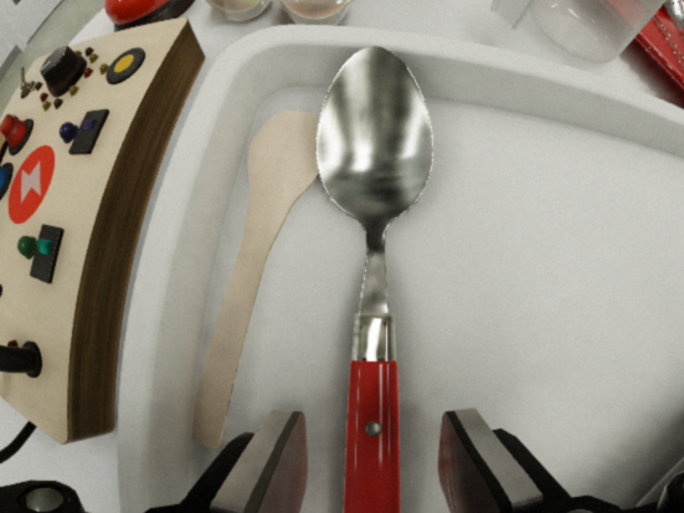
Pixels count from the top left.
Prompt: quick check: the wooden control board at (102,142) left or right of the tool tip
Response: left

Prompt: quick check: the wooden spoon at (277,142) left or right of the tool tip
Response: left

Prompt: quick check: the spot at pixel (584,191) left or right of the tool tip
Response: right

Prompt: quick check: the spot at pixel (445,263) left or right of the tool tip
Response: right

